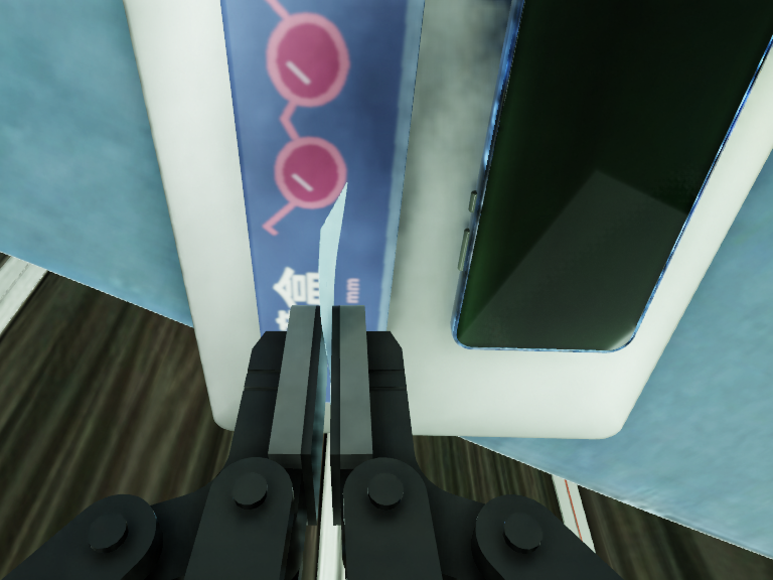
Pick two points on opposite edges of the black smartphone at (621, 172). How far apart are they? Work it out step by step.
Actual size ~ 7.8 cm
Edge pixels: (484, 143), (704, 190)
Size in pixels = sqrt((704 - 484)**2 + (190 - 143)**2) = 225 px
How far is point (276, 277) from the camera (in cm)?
17.6
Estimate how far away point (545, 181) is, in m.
0.18
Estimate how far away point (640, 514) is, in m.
1.03
